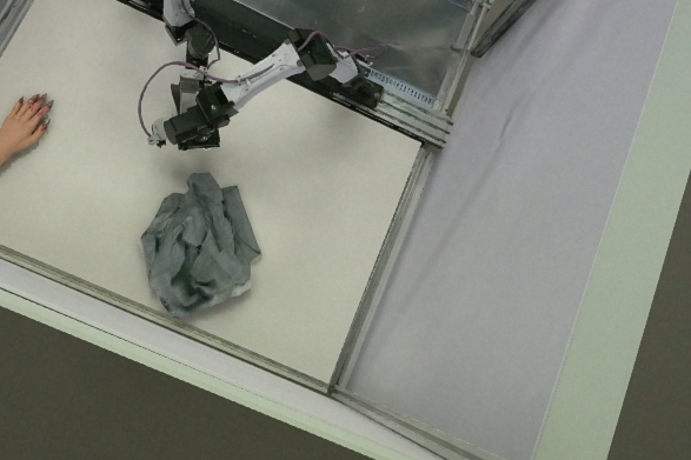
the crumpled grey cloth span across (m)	0.28
